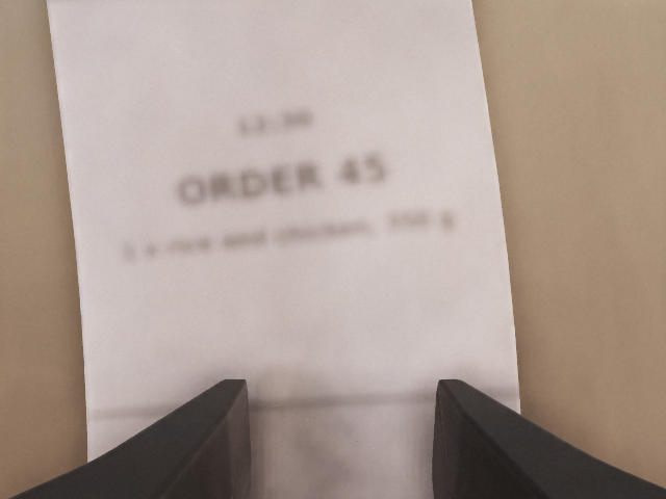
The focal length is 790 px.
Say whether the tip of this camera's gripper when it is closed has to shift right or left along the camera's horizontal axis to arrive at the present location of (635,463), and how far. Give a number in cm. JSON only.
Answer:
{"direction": "right", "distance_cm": 3.9}

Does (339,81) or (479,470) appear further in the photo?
(339,81)

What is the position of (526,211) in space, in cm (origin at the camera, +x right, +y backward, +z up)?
(2.6, -10.6, 0.5)

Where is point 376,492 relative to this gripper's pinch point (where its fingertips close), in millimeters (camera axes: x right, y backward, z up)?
(5, -8, -10)

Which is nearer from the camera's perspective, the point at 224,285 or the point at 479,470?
the point at 479,470

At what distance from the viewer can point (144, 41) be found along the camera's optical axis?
106mm

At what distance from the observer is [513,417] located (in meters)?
0.072

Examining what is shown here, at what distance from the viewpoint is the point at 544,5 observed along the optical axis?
4.24 inches

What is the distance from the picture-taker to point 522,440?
0.064 metres

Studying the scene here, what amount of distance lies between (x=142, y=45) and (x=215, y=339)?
4.1 centimetres

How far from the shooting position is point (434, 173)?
105 mm

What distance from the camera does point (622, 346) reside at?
0.105 meters

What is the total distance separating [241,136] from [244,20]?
0.016m

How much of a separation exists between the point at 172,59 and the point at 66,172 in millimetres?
21

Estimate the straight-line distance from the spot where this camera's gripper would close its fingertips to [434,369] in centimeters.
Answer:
1.6

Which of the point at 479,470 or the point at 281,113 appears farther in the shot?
the point at 281,113

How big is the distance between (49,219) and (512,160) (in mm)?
63

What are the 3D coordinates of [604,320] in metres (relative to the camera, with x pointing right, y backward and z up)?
(0.036, -0.105, -0.010)

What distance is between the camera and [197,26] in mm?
106

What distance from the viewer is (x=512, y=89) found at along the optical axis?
10.7cm

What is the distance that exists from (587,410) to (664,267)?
0.86 inches

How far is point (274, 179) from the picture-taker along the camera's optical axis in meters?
0.105

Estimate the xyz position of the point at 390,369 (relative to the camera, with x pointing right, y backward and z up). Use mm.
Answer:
(8, -104, -16)
